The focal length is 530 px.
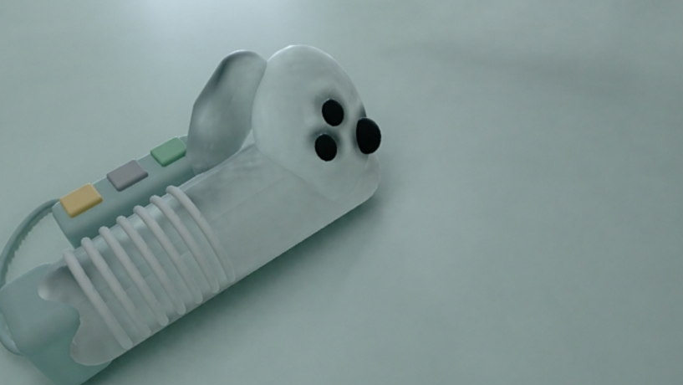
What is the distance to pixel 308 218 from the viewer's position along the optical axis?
0.571 ft

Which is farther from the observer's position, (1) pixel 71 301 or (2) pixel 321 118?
(2) pixel 321 118

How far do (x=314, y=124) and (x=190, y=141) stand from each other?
1.65 inches

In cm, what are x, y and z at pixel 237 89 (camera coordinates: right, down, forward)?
(-3.4, -3.3, 17.0)

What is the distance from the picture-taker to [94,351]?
0.14 metres

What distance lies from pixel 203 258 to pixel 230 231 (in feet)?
0.04

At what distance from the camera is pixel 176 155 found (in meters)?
0.17

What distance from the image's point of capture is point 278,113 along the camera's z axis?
167mm

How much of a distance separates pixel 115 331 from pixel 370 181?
0.321ft

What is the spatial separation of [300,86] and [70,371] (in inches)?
4.30

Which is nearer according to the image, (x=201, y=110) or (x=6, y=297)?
(x=6, y=297)

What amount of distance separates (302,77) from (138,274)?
79mm

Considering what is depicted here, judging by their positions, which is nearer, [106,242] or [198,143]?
[106,242]

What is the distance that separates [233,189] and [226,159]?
16mm

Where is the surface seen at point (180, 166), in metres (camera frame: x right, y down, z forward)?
(-0.053, -0.008, 0.170)

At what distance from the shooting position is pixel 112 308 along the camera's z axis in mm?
144

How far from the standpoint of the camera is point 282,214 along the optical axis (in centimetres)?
16.7

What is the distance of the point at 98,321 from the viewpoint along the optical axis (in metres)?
0.14

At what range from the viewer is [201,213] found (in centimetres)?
15.7

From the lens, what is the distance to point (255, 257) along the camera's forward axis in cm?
16.7

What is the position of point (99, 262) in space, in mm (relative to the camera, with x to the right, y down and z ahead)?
(-68, 20, 144)
